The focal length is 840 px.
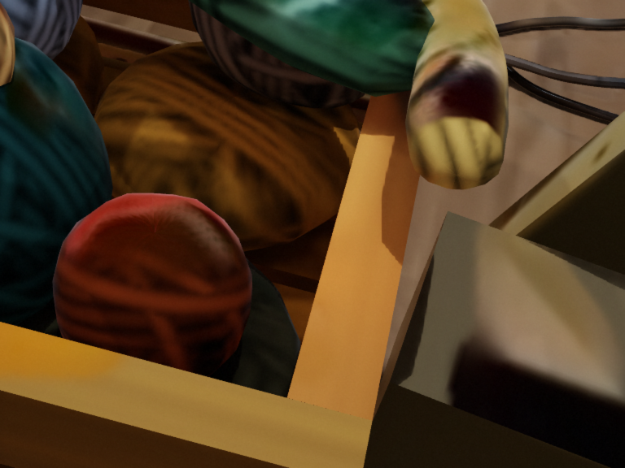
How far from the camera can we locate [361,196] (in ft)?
0.577

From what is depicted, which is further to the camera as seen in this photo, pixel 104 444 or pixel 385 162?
pixel 385 162

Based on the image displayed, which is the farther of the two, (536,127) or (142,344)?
(536,127)

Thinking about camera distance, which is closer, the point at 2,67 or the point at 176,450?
the point at 176,450

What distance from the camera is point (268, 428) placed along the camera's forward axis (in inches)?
5.43

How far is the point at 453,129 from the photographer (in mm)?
148

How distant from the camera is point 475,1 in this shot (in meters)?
0.196

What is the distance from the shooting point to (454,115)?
0.494ft

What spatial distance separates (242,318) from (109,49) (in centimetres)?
18.8

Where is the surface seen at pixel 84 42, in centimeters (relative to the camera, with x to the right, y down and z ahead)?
(-8.0, -6.7, 29.2)

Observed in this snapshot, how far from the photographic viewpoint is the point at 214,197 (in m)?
0.255

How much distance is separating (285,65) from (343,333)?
129 mm

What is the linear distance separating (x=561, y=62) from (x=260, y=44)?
244 millimetres

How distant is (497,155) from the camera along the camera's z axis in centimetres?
15.0

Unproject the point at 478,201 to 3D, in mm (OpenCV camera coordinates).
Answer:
(65, -13, 327)

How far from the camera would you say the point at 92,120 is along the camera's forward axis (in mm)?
216
